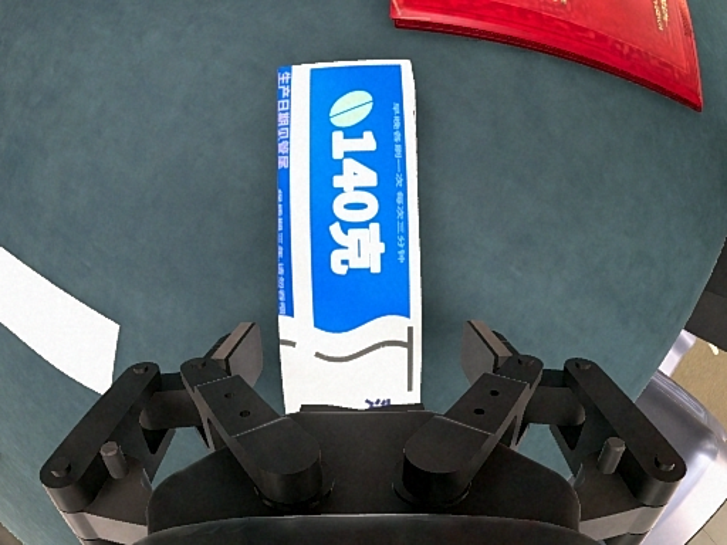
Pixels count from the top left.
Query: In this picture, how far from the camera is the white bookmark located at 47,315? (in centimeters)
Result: around 18 centimeters
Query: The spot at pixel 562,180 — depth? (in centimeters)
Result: around 16 centimeters
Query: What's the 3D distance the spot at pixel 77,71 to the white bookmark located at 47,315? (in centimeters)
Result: around 17 centimeters
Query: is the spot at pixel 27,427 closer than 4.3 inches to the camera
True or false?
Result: false
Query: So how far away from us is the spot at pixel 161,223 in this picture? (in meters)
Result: around 0.17 meters
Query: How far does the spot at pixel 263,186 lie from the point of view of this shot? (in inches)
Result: around 7 inches
